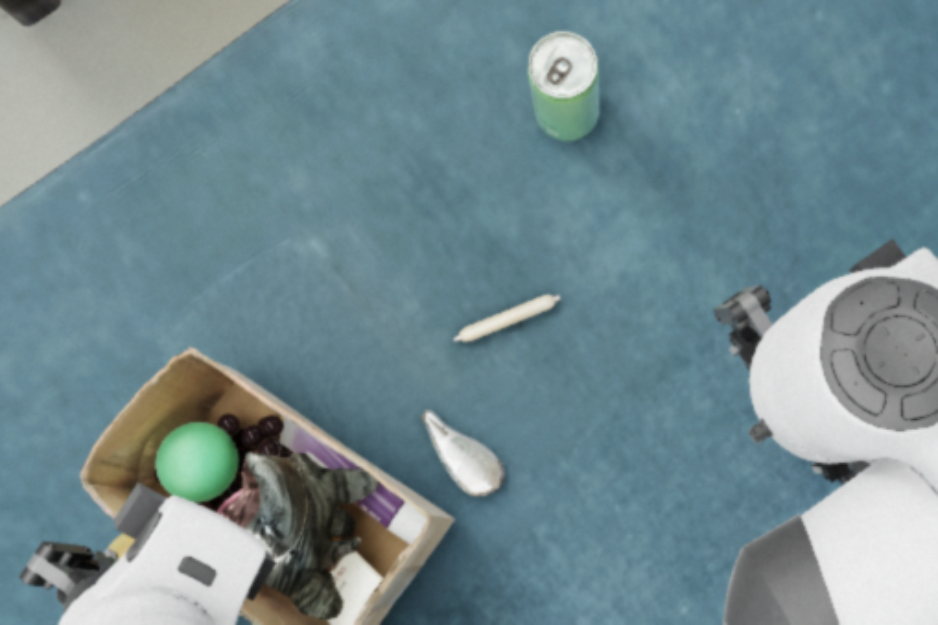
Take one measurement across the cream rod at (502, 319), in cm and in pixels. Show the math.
Physical size ≈ 9.9 cm
Opposite edges: (453, 339), (560, 297)
Apparent size = √((560 - 453)² + (339 - 297)²) = 115 px
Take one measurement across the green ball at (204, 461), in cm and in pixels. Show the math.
Physical size ≈ 6.1 cm
Opposite edges: (157, 461), (237, 461)
Apparent size = 237 - 157 = 80 px
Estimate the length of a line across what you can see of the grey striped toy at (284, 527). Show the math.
Physical size ≈ 11.5 cm
Opposite edges: (219, 508), (357, 549)
Apparent size = √((357 - 219)² + (549 - 508)²) = 144 px
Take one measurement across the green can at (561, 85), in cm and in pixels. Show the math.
Physical size ≈ 5.5 cm
Opposite edges: (530, 85), (598, 85)
Apparent size = 598 - 530 = 68 px
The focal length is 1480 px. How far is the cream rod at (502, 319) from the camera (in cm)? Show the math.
Distance = focal length · physical size / apparent size = 1480 · 9.9 / 115 = 127.4 cm
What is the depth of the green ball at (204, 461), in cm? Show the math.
Distance = focal length · physical size / apparent size = 1480 · 6.1 / 80 = 112.8 cm
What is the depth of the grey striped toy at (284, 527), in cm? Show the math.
Distance = focal length · physical size / apparent size = 1480 · 11.5 / 144 = 118.2 cm
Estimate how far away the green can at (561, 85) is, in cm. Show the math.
Distance = focal length · physical size / apparent size = 1480 · 5.5 / 68 = 119.7 cm
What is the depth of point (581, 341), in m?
1.285
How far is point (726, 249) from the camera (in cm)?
130.4
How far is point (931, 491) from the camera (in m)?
0.670
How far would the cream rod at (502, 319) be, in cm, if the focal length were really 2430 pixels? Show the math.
Distance = focal length · physical size / apparent size = 2430 · 9.9 / 115 = 209.2 cm
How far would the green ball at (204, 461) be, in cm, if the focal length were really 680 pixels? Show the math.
Distance = focal length · physical size / apparent size = 680 · 6.1 / 80 = 51.9 cm
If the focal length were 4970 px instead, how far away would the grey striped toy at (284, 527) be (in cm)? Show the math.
Distance = focal length · physical size / apparent size = 4970 · 11.5 / 144 = 396.9 cm
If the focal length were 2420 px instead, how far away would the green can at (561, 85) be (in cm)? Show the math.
Distance = focal length · physical size / apparent size = 2420 · 5.5 / 68 = 195.7 cm
